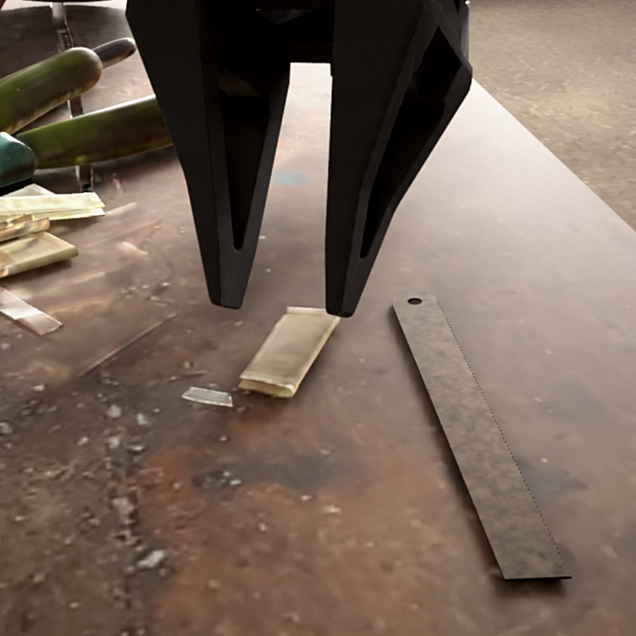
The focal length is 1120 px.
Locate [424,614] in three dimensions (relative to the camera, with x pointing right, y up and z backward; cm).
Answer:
(1.9, -5.4, -20.5)

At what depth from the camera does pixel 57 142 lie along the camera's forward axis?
1.261ft

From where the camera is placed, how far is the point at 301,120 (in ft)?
1.417

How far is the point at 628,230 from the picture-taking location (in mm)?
339

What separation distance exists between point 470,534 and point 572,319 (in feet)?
0.298

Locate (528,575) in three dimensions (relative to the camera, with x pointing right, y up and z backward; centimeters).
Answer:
(4.0, -4.8, -21.0)

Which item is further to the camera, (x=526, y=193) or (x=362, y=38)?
(x=526, y=193)

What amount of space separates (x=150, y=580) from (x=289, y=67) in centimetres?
16.6

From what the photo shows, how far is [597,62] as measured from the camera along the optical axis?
2.118m

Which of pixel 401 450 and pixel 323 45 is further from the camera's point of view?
pixel 323 45

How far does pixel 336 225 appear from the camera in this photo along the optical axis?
270mm

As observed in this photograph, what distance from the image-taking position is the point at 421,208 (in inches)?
14.11

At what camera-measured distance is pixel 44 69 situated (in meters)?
0.436

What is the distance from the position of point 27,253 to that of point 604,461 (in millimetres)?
179

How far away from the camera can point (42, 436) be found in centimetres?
25.8

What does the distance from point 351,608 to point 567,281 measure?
13.8 cm

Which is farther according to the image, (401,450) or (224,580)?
(401,450)
